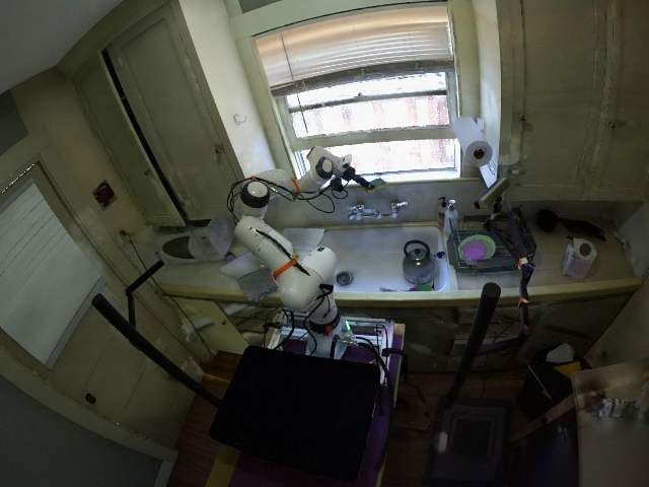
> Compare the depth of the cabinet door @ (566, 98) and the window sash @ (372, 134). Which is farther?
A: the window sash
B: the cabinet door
A
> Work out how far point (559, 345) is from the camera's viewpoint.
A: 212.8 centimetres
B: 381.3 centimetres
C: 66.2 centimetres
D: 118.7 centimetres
D
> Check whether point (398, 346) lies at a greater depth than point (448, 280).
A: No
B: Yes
A
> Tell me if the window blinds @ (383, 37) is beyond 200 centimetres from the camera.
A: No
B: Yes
A
